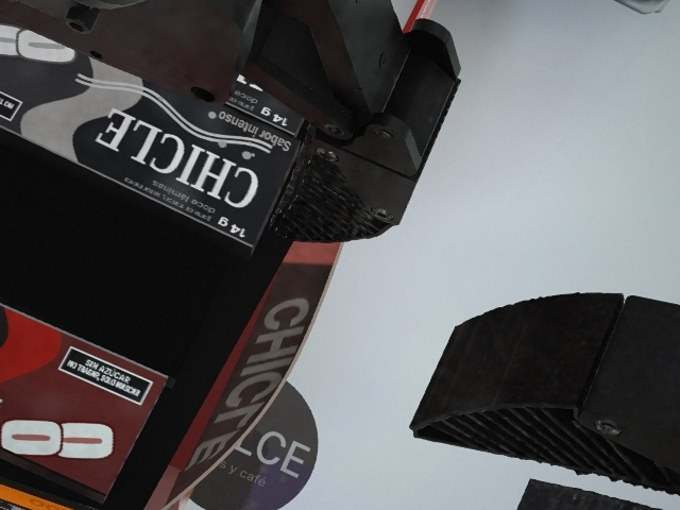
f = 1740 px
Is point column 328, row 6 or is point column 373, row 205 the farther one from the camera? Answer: point column 373, row 205
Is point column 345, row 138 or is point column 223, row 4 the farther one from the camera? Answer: point column 345, row 138
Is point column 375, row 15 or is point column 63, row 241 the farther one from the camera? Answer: point column 63, row 241
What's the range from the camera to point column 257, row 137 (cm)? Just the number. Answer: 46.3
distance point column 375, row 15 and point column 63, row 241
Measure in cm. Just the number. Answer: 13.9
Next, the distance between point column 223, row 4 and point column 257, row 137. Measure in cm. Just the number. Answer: 16.8
